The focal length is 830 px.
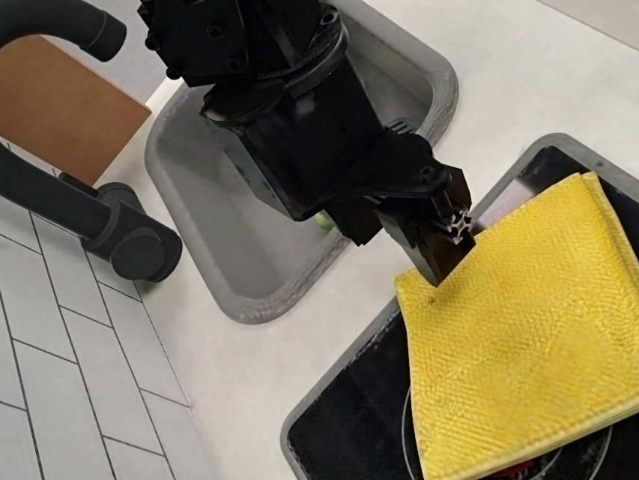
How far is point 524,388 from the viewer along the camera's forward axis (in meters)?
0.30

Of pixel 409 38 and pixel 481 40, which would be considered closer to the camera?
pixel 481 40

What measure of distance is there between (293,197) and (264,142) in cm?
2.4

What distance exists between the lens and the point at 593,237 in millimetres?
310

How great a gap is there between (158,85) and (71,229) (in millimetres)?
1761

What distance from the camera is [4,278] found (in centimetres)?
41.8

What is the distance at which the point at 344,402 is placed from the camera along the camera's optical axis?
37.2cm

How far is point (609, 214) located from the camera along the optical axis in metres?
0.32

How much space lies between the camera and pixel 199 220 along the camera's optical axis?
52.6 cm

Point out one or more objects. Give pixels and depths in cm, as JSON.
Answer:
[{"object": "yellow towel", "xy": [516, 355], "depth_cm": 31.0}]

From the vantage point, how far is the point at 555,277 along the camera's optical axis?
314 millimetres

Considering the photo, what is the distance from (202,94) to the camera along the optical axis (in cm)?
60.2

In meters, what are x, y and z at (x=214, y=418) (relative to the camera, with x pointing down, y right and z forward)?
(0.093, -0.055, 0.431)

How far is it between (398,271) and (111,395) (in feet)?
0.49

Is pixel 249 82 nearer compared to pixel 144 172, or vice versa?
pixel 249 82

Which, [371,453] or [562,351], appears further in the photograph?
[371,453]

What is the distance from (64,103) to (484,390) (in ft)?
1.32

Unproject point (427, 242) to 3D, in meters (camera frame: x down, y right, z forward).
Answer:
(0.001, 0.037, 0.284)
